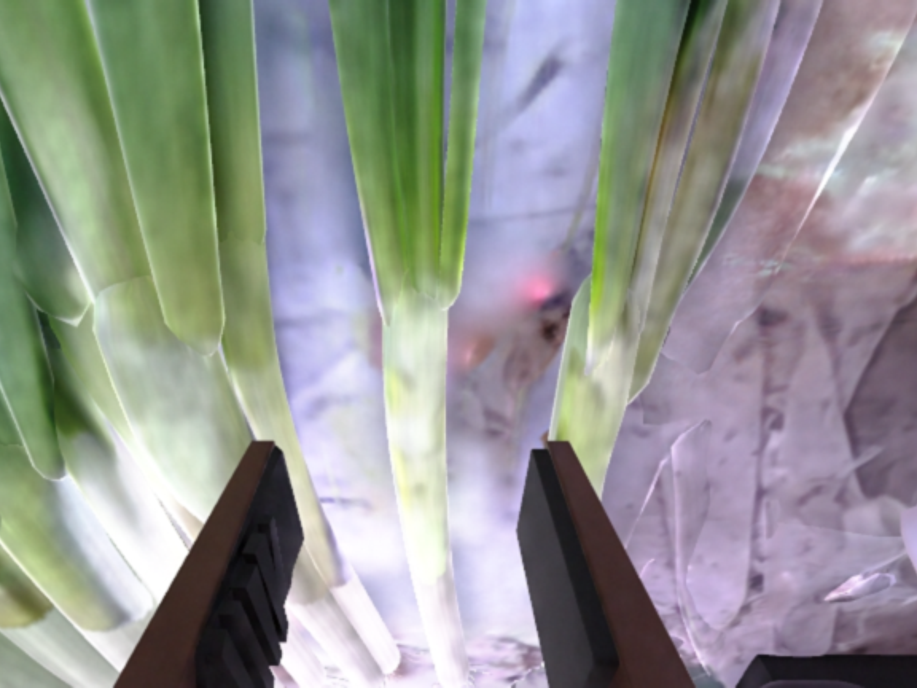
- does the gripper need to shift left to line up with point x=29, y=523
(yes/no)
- Yes
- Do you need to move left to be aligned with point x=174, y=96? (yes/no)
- Yes
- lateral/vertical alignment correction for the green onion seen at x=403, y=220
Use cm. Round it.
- Jog 0 centimetres to the left and 3 centimetres up.
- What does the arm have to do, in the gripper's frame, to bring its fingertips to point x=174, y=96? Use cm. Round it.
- Using the gripper's own axes, the move from the fingertips to point x=174, y=96 is 4 centimetres to the left, 7 centimetres up and 3 centimetres forward.
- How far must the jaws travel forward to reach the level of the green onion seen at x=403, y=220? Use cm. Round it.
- Something like 7 centimetres.
